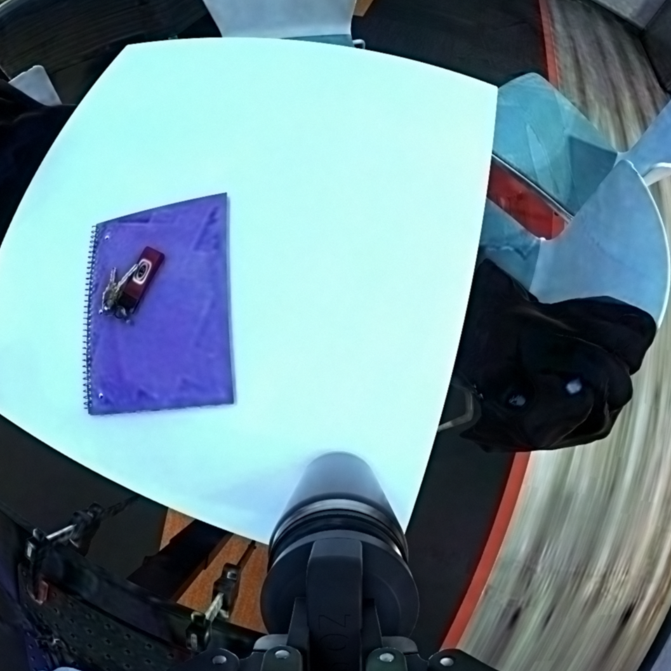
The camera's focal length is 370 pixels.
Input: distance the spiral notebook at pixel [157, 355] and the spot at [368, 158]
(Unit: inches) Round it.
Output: 14
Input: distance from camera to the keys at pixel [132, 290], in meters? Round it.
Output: 0.41
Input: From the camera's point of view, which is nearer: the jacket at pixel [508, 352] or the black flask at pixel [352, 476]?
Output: black flask
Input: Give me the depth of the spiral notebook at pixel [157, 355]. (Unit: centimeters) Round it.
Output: 40
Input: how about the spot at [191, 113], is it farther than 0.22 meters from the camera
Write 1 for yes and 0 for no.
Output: 1
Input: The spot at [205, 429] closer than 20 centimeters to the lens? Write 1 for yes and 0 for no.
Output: 0
